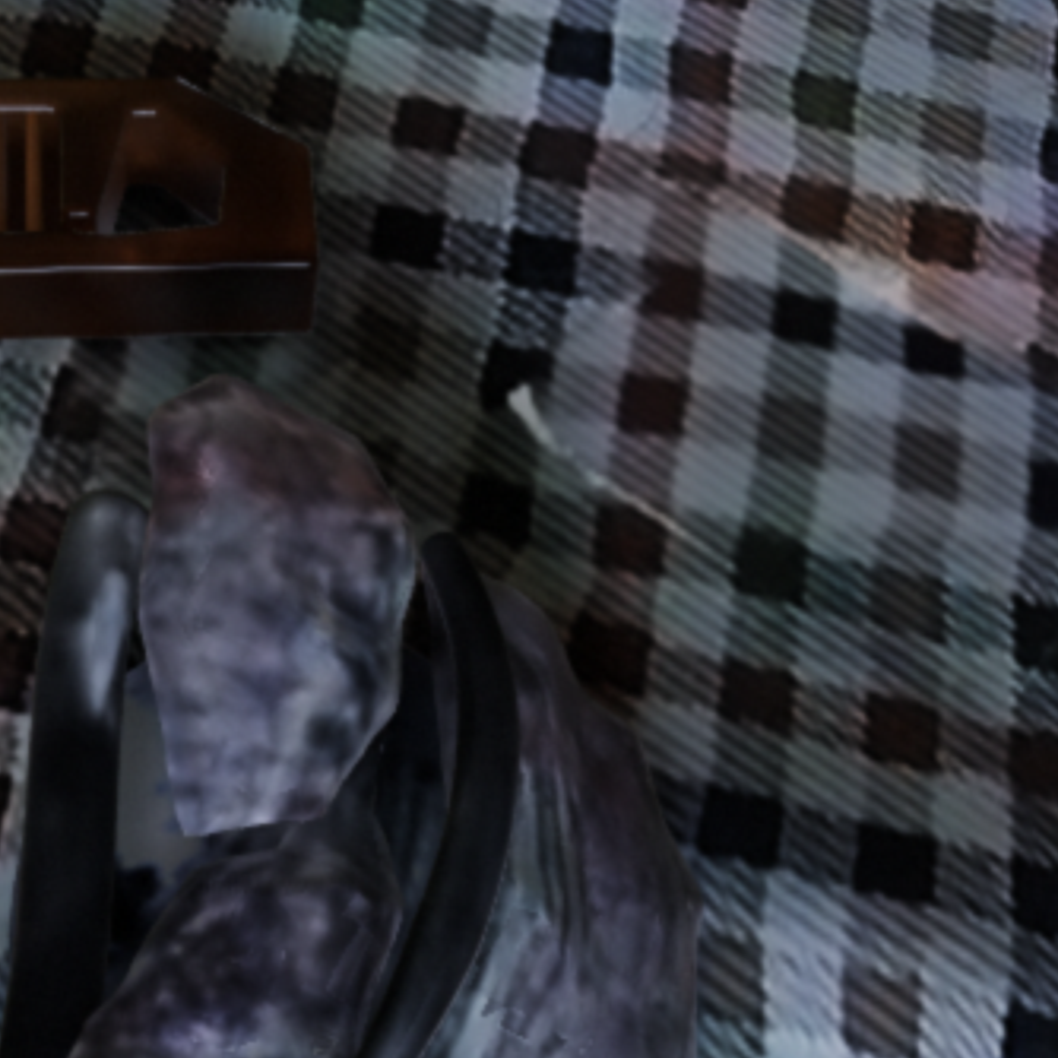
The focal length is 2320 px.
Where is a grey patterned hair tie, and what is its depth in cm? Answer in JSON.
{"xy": [216, 882], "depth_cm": 16.7}
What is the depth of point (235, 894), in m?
0.165
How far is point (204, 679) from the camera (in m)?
0.173
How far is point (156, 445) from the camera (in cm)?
18.3
